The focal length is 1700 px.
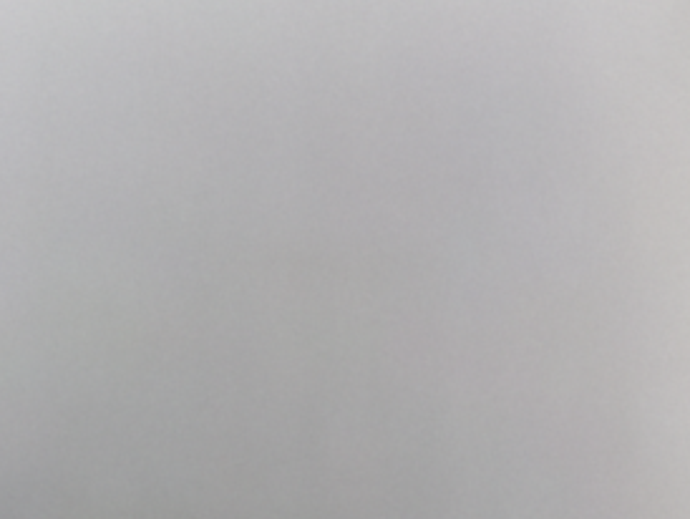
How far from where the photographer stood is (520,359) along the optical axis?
0.301 feet

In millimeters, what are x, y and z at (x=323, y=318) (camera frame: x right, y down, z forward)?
(-1, 3, 93)

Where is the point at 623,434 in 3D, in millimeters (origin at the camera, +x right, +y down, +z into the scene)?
(15, 9, 91)

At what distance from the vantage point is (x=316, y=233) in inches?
3.66

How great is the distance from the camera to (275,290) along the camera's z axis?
0.305ft

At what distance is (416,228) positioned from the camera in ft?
0.303

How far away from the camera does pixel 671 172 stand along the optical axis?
9.1 cm

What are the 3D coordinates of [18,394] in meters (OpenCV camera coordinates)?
(-0.018, 0.008, 0.095)

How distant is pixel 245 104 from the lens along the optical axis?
0.307ft

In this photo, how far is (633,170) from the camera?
91 millimetres

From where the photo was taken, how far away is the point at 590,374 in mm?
91

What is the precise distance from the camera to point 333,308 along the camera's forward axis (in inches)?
3.65
